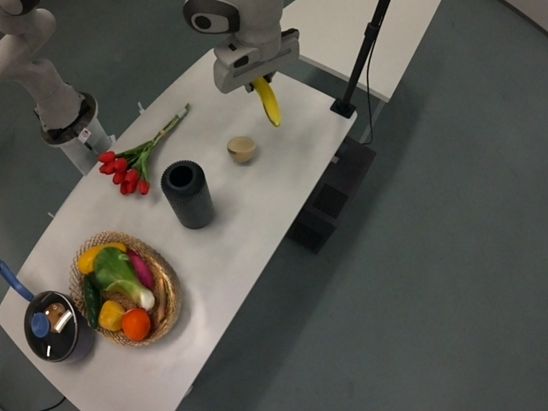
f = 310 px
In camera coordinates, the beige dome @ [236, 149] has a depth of 33 inches.
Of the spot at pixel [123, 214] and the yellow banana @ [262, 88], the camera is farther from the spot at pixel [123, 214].
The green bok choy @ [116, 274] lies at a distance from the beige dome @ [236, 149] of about 17 inches.
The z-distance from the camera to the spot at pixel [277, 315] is 56 inches.
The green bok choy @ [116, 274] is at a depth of 26 inches.
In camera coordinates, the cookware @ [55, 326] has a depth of 22 inches.
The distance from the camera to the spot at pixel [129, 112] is 73 inches.
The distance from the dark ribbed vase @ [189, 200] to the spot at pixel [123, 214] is 11 inches.
